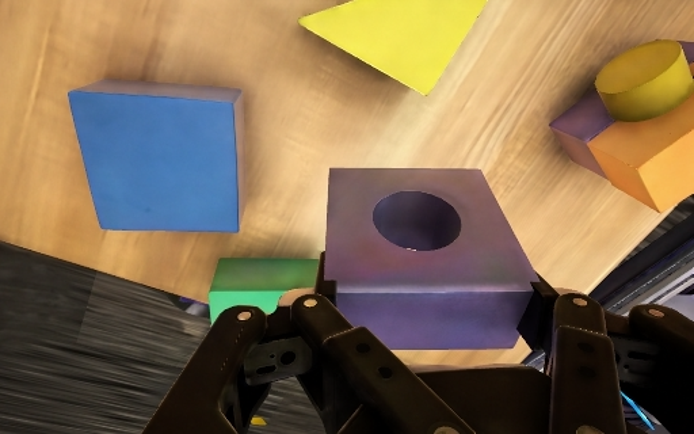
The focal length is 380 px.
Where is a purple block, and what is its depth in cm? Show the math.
Position in the image: (472, 244)
Opposite edges: (325, 259), (527, 259)
Apparent size = 527 − 325 = 202 px
True size ≈ 7.4 cm
Depth = focal length × true size ÷ apparent size = 380 × 7.4 ÷ 202 = 13.9 cm
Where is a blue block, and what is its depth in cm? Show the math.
Position in the image: (163, 176)
Opposite edges: (155, 230), (158, 82)
Apparent size = √((158 − 155)² + (230 − 82)²) = 148 px
True size ≈ 7.9 cm
Depth = focal length × true size ÷ apparent size = 380 × 7.9 ÷ 148 = 20.3 cm
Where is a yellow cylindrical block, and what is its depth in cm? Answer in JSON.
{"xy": [641, 71], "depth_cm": 19.8}
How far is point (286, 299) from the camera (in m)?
0.127
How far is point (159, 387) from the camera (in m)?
1.688
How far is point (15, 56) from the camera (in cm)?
20.1
